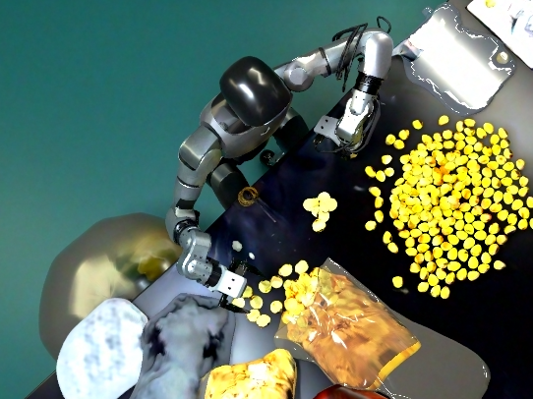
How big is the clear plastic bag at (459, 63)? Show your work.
Real size: about 27.2 cm
Opposite edges: (415, 28), (497, 93)
Size in pixels = sqrt((497 - 415)^2 + (93 - 28)^2) = 105 px
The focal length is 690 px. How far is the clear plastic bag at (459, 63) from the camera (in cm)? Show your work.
Distance = focal length * real size / size in pixels = 690 * 27.2 / 105 = 178.7 cm
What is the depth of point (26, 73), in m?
2.878
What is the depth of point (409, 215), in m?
1.749
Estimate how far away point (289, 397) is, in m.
1.650
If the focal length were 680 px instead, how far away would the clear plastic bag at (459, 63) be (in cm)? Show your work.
Distance = focal length * real size / size in pixels = 680 * 27.2 / 105 = 176.2 cm
